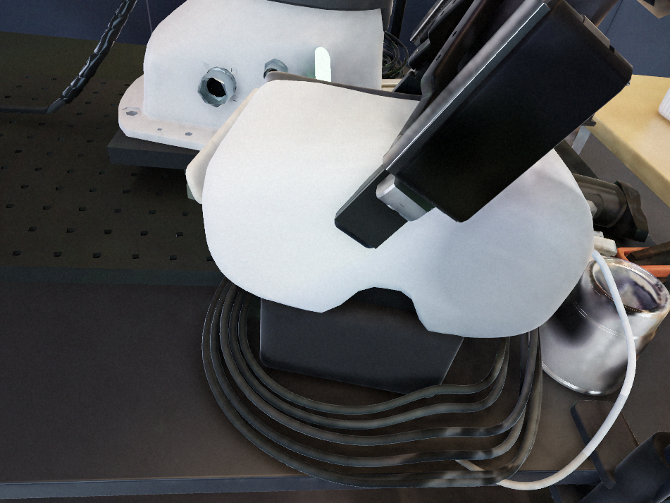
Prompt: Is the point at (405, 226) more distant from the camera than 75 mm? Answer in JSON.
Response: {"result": true}

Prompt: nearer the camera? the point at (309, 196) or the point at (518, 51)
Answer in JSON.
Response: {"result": "point at (518, 51)"}

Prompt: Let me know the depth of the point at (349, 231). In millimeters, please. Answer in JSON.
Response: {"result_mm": 180}

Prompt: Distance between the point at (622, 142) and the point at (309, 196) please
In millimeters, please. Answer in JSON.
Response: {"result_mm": 586}

